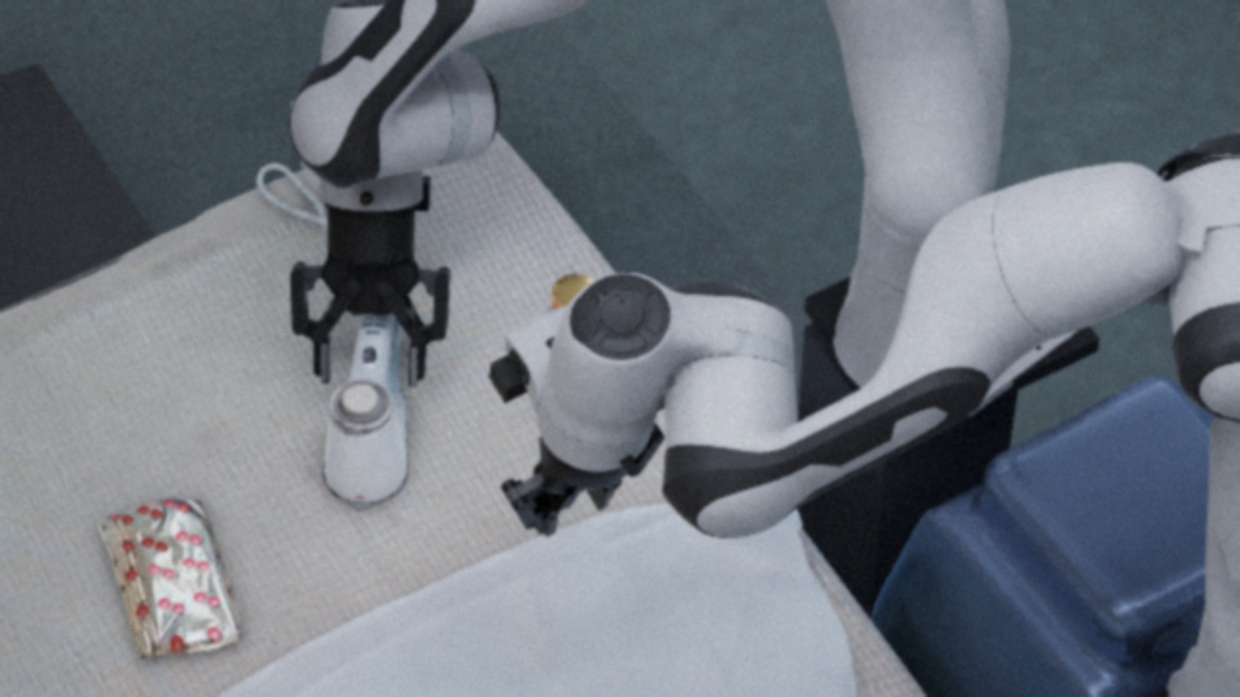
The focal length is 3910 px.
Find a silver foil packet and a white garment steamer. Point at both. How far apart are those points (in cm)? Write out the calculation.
Silver foil packet: at (157, 560), depth ≈ 334.3 cm
White garment steamer: at (355, 471), depth ≈ 336.0 cm
Gap in the image plane ≈ 18.4 cm
Depth gap = 336.0 - 334.3 = 1.7 cm
Straight-line distance = √(gap in the image plane² + depth gap²) = √(18.4² + 1.7²) = 18.5 cm
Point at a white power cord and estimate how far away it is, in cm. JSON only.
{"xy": [309, 194], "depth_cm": 358.8}
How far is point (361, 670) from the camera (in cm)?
329.2
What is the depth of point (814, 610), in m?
3.33
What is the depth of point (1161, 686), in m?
3.36
